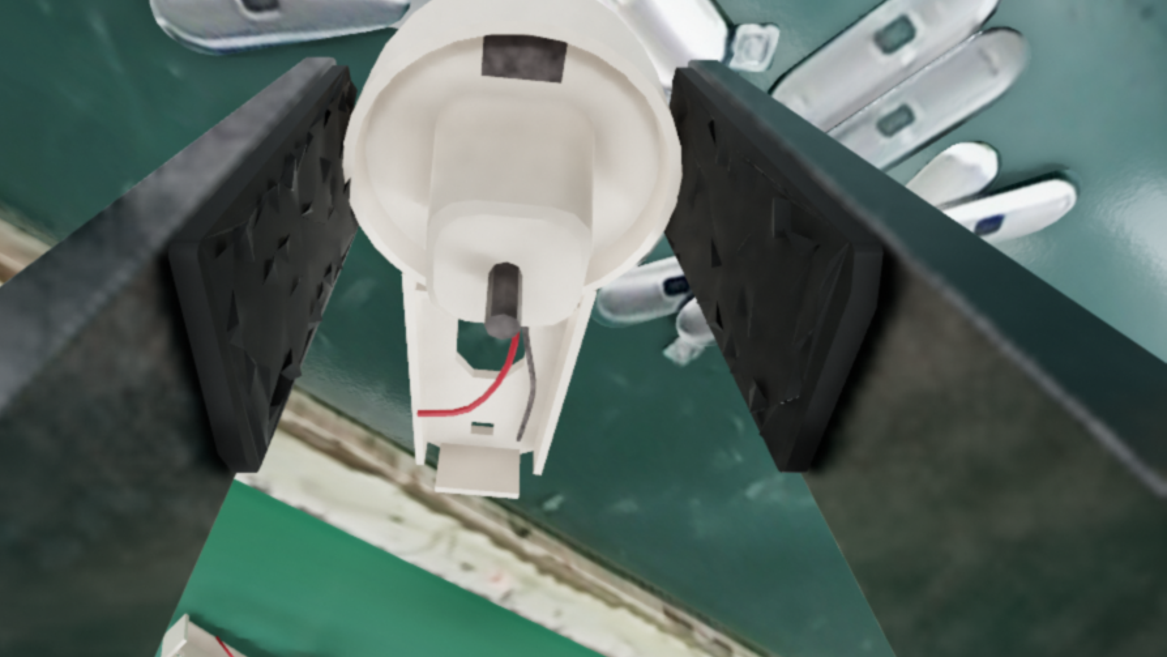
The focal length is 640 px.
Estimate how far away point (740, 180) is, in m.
0.062
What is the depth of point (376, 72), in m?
0.077
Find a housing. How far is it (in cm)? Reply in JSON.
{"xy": [556, 178], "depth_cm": 7.0}
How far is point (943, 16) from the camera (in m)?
0.136
